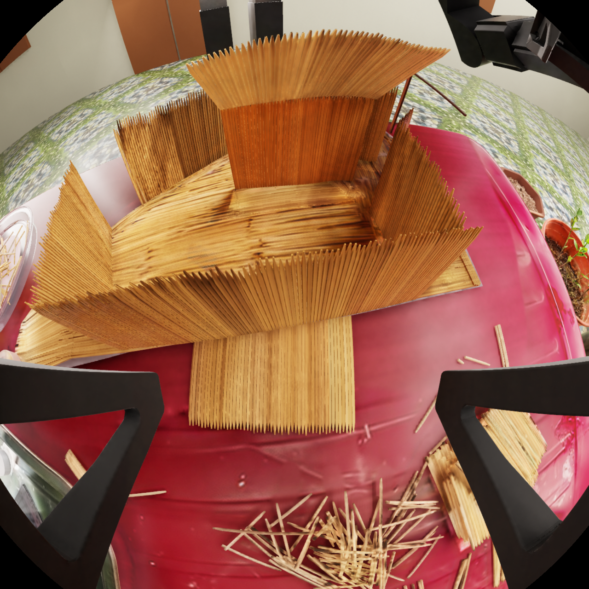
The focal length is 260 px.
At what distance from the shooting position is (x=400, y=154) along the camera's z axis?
101 millimetres

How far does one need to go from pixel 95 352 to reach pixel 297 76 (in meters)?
0.163

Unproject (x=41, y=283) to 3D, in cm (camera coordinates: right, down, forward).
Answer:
(-9.5, -0.4, 6.4)

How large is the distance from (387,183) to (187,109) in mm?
125

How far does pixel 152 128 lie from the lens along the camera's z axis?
11.4 cm

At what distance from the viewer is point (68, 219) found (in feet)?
0.284

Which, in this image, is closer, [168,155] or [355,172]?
[168,155]

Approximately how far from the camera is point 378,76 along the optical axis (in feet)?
0.236

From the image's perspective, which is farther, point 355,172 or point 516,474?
point 355,172

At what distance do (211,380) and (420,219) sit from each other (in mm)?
120

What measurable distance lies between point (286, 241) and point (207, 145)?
3.73 inches

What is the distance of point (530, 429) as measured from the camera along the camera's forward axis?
87mm

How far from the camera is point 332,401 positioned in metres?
0.110

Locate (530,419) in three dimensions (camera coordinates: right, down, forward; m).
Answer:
(0.133, 0.071, 0.089)

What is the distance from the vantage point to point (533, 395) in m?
0.034

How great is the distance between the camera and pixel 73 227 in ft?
0.300

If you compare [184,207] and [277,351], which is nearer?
[277,351]
